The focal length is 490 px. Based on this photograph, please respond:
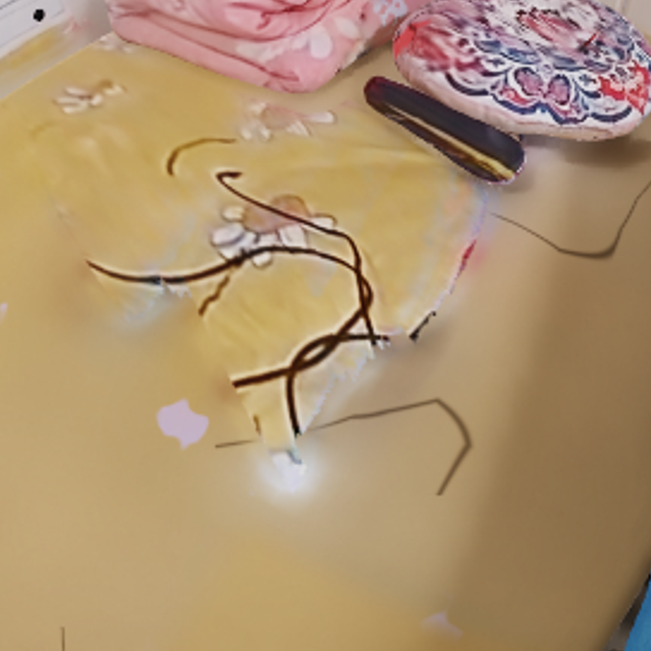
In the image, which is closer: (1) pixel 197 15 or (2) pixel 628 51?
(2) pixel 628 51

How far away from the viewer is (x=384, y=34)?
778 mm

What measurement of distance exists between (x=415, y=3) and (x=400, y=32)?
23.1 cm

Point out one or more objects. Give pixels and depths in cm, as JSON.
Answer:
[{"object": "round patterned cushion", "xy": [494, 49], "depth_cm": 51.9}]

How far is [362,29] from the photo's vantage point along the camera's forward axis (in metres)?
0.735

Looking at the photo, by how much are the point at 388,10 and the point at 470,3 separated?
21.5 centimetres

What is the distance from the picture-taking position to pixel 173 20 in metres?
0.794

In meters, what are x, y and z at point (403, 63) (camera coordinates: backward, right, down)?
(-0.613, 0.105, -0.363)

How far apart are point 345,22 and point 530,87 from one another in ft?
1.225

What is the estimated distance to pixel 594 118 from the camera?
1.621 ft

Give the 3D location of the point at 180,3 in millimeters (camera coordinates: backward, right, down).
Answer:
(-743, -286, -568)

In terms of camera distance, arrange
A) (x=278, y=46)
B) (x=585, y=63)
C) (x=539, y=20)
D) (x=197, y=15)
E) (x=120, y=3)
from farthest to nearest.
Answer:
1. (x=120, y=3)
2. (x=197, y=15)
3. (x=278, y=46)
4. (x=539, y=20)
5. (x=585, y=63)

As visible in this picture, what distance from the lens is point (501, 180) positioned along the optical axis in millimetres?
554

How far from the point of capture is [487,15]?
0.561 m

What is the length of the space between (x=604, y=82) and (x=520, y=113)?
0.122 meters

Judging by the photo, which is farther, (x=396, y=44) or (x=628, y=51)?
(x=396, y=44)

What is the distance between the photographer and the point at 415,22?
1.984 feet

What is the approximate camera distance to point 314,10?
664 mm
